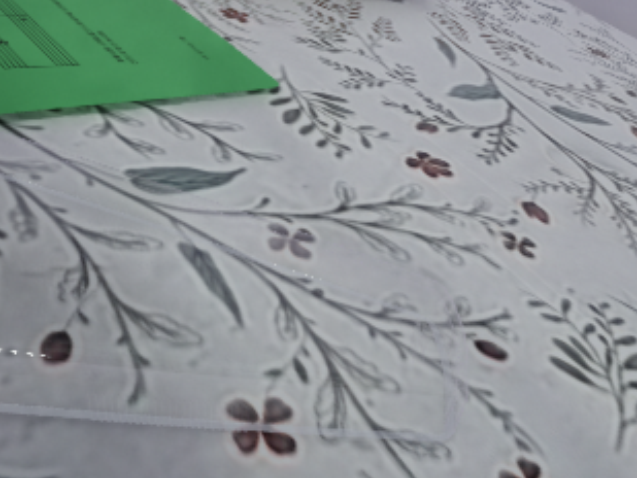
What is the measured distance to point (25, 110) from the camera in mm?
186

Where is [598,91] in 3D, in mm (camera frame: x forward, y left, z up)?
(362, -149, 78)

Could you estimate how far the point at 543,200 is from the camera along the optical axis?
235mm

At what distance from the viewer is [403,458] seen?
0.412 feet

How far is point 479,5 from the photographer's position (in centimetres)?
44.8

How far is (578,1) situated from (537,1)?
2.73 inches

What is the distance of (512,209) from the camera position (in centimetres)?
22.4

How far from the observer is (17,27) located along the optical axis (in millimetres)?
226

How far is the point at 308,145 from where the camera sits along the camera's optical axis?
0.726 ft

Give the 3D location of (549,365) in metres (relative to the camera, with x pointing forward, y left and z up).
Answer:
(0.161, -0.056, -0.031)

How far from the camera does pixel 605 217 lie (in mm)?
238

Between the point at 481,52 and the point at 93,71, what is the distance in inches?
8.67

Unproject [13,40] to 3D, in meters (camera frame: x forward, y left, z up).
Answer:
(0.217, 0.099, 0.064)

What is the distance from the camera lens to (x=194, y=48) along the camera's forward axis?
10.01 inches

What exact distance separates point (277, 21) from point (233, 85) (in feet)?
0.291
